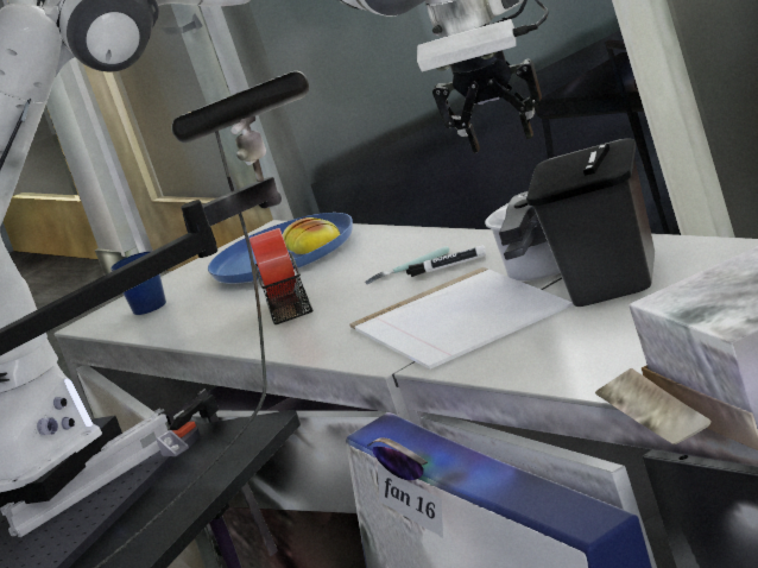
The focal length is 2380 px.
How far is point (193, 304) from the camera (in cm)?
375.0
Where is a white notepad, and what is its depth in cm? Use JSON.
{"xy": [461, 305], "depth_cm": 326.6}
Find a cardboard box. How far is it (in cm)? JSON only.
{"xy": [678, 414], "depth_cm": 254.8}
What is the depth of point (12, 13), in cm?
304.2
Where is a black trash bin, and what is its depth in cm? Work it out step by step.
Position in the image: (616, 216)
Endpoints: (587, 192), (629, 294)
Span in pixels = √((629 − 587)² + (294 − 192)²) = 110 px
Physical span ≈ 14.8 cm
Depth = focal length × physical span / span in pixels = 2380 × 14.8 / 110 = 320.2 cm
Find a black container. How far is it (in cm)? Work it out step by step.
Position in the image: (573, 178)
Endpoints: (529, 186), (634, 157)
Span in pixels = √((634 − 529)² + (186 − 157)²) = 109 px
Physical span ≈ 14.1 cm
Depth = focal length × physical span / span in pixels = 2380 × 14.1 / 109 = 307.9 cm
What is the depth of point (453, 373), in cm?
303.3
